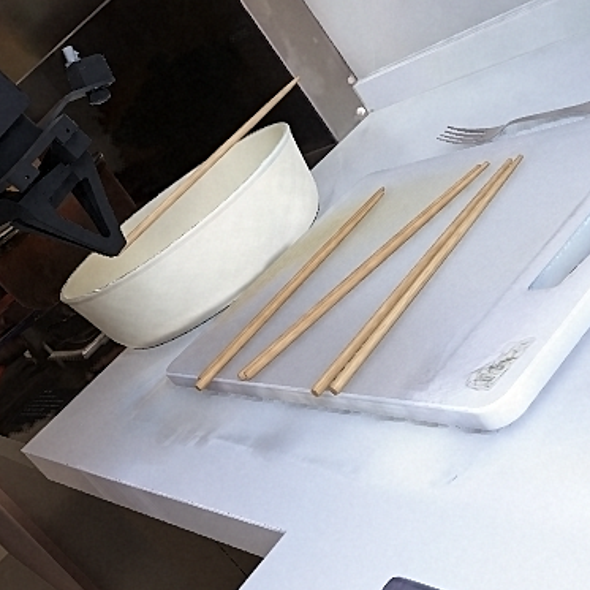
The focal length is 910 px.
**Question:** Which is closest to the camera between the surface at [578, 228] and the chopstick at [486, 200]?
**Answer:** the surface at [578, 228]

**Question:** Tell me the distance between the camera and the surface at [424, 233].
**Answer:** 64.6 centimetres

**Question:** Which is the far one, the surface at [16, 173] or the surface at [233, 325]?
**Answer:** the surface at [233, 325]

